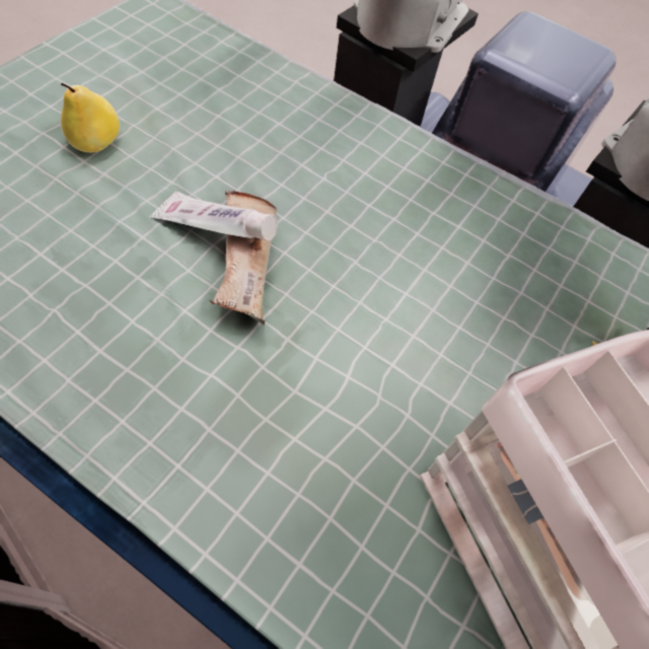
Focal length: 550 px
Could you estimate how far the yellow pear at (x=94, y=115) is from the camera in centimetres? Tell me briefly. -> Estimated at 73.2cm.
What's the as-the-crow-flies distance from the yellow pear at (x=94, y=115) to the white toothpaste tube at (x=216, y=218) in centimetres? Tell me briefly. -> Roughly 23.7cm in a straight line.
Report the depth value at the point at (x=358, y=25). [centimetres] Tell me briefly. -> 95.3cm, roughly.
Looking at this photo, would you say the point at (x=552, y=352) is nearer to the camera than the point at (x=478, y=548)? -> No.
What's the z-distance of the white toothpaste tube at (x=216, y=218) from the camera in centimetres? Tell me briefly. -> About 67.1cm.
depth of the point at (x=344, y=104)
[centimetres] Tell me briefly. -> That's 87.4cm.
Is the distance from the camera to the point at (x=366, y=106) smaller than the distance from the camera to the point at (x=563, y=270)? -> No.
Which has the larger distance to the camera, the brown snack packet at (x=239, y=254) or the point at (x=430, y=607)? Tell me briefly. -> My answer is the brown snack packet at (x=239, y=254).
